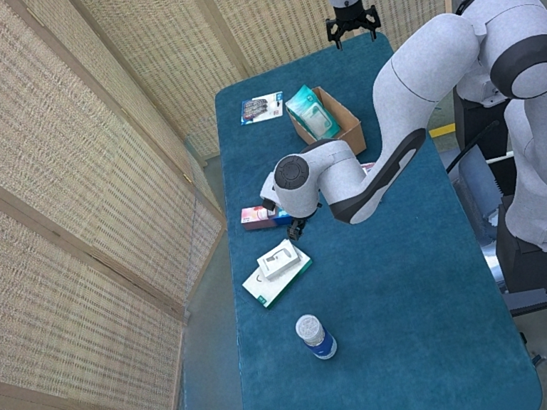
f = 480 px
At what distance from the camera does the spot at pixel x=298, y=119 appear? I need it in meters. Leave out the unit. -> 1.55
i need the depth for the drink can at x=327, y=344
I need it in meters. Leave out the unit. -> 1.17
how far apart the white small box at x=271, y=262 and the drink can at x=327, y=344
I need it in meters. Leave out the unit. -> 0.31
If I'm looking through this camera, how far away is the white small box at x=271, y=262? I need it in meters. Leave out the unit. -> 1.38
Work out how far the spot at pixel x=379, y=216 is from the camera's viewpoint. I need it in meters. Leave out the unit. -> 1.40
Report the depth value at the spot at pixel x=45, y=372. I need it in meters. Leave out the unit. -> 1.46
